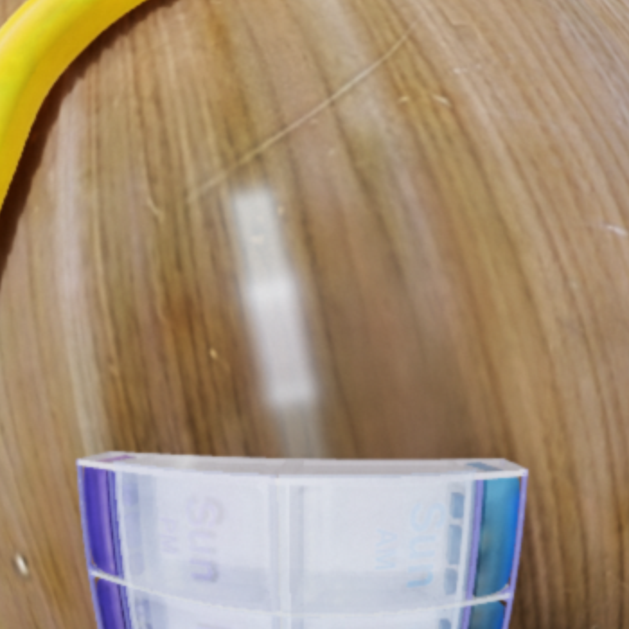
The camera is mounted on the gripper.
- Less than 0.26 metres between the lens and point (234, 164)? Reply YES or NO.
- YES
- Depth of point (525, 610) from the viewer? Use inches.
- It's 4 inches away.
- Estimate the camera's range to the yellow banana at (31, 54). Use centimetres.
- Roughly 12 centimetres from the viewpoint.
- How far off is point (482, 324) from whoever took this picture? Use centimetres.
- Close to 11 centimetres.
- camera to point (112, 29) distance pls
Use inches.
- That's 6 inches.
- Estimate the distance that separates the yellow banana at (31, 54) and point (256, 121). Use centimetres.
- It comes to 10 centimetres.
